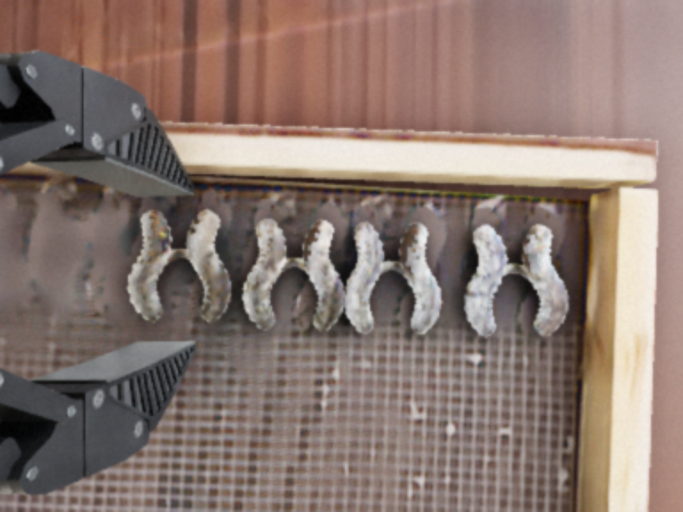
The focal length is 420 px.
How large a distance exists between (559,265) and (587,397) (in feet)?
0.219

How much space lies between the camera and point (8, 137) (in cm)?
9.5

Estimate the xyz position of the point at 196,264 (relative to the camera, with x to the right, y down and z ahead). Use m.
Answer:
(-0.070, 0.004, 0.203)

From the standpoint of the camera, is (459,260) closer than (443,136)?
No

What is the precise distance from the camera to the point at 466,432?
0.212 meters

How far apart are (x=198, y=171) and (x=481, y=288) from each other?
5.97 inches

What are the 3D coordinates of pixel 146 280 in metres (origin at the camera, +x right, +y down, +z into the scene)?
(-0.094, 0.011, 0.203)

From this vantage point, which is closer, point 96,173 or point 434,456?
point 96,173

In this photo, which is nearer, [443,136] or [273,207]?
[443,136]

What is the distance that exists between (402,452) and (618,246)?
143mm

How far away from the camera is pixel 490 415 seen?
8.34 inches

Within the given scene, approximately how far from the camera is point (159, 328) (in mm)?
215

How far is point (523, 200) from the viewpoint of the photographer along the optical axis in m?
0.214

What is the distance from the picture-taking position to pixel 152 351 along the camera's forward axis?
174 millimetres

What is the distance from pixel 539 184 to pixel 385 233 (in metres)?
0.082

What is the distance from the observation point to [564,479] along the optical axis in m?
0.210

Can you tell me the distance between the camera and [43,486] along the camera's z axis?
10.4cm
